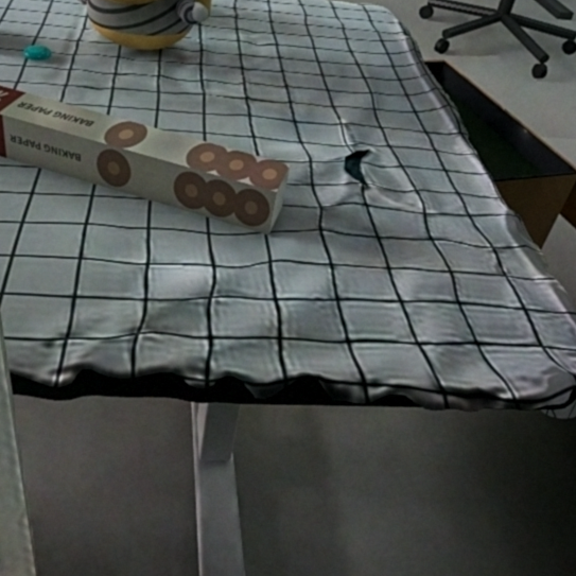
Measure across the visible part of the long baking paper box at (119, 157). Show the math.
Real span ≈ 5.9 cm
Endpoints: (111, 188), (130, 120)
Apparent span = √((130 - 111)² + (188 - 120)²) = 71 px
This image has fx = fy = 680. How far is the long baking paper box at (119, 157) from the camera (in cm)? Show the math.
Depth = focal length × real span / apparent span = 680 × 5.9 / 71 = 56.5 cm
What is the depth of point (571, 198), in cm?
134.1
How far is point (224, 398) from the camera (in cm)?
43.3
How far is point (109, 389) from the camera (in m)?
0.424
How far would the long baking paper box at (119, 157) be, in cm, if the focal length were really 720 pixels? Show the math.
Depth = focal length × real span / apparent span = 720 × 5.9 / 71 = 59.8 cm
